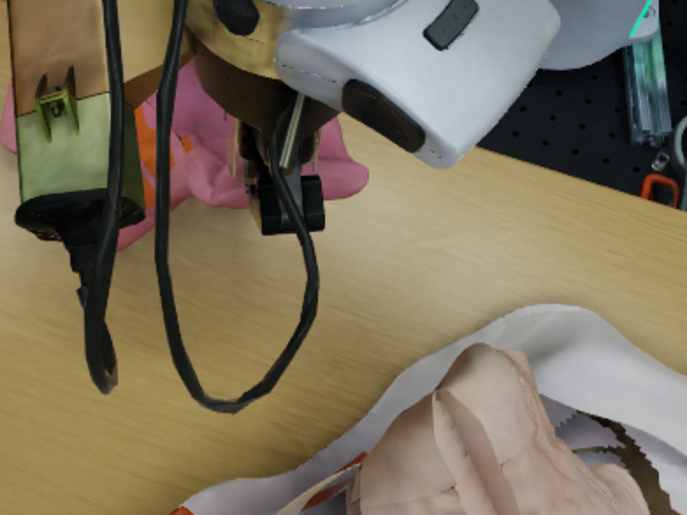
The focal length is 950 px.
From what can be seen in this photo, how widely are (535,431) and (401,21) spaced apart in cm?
24.9

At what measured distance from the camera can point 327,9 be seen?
10.70 inches

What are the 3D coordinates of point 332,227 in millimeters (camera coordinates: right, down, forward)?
(-7, -20, 625)

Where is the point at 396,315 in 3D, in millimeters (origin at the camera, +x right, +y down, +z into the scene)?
(32, 36, 606)

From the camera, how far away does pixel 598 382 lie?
21.86 inches

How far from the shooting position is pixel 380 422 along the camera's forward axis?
571mm

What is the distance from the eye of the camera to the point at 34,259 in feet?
1.96

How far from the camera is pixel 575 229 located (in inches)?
25.24

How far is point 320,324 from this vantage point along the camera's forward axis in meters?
0.60

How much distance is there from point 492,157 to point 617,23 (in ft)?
0.71

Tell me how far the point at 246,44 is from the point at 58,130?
0.07 metres

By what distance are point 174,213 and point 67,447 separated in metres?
0.16

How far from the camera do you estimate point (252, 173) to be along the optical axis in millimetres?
446

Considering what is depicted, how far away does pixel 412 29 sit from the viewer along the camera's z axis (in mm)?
290

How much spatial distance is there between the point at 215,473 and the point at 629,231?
0.31 m

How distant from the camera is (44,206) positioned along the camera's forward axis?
0.29m

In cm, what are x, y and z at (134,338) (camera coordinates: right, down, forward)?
(-13.0, 5.0, 58.4)
